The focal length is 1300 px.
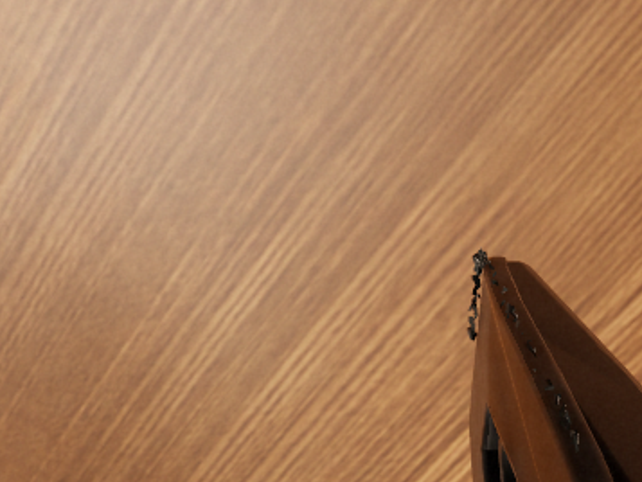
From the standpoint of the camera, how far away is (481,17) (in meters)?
0.244

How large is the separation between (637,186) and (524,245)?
2.7 cm

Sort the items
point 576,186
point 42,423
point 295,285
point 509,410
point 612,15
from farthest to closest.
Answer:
point 42,423 > point 295,285 > point 576,186 > point 612,15 > point 509,410

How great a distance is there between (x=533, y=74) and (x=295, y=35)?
0.046m

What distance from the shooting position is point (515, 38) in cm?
24.6

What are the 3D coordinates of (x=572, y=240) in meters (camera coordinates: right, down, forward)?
(0.053, 0.000, 0.273)

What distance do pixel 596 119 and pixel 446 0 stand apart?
0.128 ft

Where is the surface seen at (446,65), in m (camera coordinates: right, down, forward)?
(0.024, -0.034, 0.251)

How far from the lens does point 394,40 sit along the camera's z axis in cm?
24.9

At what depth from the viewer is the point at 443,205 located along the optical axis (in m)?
0.270

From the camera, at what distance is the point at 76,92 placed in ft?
0.856

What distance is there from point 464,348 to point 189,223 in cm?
6.8

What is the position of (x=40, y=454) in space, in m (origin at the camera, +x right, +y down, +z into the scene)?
(-0.070, 0.053, 0.324)

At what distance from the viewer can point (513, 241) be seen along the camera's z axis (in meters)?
0.274

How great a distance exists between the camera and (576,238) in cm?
27.3

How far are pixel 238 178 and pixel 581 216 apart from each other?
0.234 feet

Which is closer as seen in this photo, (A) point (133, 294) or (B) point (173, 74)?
(B) point (173, 74)

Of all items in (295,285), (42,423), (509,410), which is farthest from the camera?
(42,423)

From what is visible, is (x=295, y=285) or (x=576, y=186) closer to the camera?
(x=576, y=186)

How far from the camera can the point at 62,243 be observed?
28.4cm

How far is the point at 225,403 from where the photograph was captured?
309mm

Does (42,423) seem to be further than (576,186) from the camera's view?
Yes
